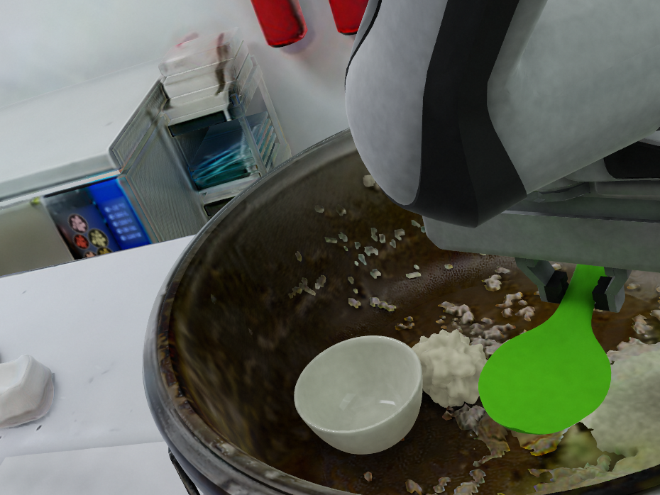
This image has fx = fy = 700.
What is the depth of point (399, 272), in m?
0.751
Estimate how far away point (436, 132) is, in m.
0.251
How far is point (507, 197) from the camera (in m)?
0.277
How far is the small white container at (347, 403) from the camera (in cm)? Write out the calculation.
Actual size ~ 10.9 cm
Opposite edges: (293, 395), (422, 395)
Size in the image = 422 - 293 = 129 px
Distance = focal length * actual size / size in the image = 700 * 10.9 / 129 = 59.1 cm
